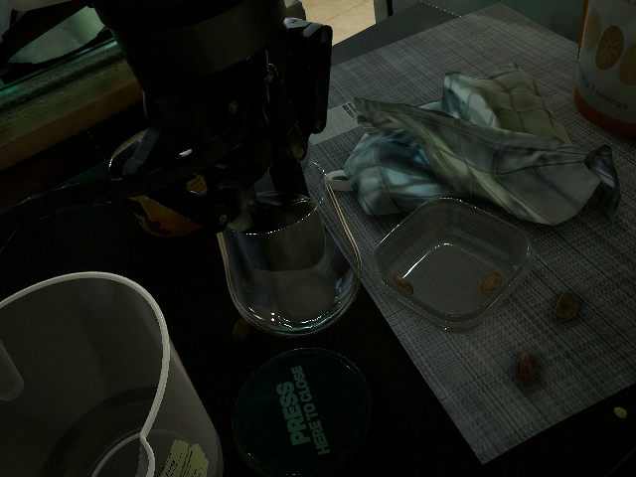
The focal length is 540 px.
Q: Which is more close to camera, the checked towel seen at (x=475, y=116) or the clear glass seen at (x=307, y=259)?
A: That would be the clear glass.
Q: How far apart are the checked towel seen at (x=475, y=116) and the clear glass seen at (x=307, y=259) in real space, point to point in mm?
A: I'd say 219 millimetres.
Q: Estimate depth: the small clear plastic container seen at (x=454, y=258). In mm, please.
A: About 393 millimetres from the camera.
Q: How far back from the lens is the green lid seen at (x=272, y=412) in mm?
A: That's 334 millimetres.
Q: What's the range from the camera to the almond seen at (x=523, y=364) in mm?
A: Depth: 322 millimetres.
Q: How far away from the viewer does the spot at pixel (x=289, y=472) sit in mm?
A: Estimated at 307 millimetres.
